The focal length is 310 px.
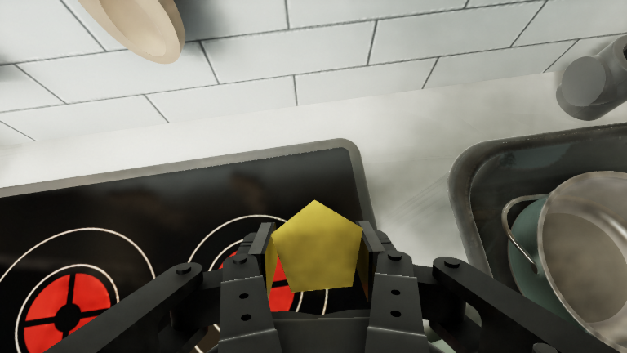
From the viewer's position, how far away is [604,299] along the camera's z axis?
23.9cm

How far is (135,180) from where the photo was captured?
215 mm

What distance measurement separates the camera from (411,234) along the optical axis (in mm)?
202

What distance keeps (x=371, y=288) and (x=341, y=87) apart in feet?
0.490

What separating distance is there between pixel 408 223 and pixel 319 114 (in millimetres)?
102

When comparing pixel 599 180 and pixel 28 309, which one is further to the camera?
pixel 599 180

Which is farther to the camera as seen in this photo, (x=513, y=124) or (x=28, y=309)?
(x=513, y=124)

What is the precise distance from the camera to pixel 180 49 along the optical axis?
13.7cm

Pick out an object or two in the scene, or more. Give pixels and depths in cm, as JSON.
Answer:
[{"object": "faucet", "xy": [593, 75], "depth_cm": 20.1}, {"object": "yellow block", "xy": [308, 236], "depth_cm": 13.1}]

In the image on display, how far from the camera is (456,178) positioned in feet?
0.682

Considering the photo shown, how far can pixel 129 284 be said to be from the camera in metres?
0.191

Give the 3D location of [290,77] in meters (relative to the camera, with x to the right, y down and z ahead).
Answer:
(-0.016, -0.066, 0.205)

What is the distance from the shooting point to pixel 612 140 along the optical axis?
8.81 inches

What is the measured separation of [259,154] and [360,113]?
0.083 m

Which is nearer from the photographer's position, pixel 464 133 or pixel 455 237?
pixel 455 237

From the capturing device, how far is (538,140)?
21.7 centimetres

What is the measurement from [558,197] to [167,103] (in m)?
0.320

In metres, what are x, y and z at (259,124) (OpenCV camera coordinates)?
(-0.041, -0.039, 0.233)
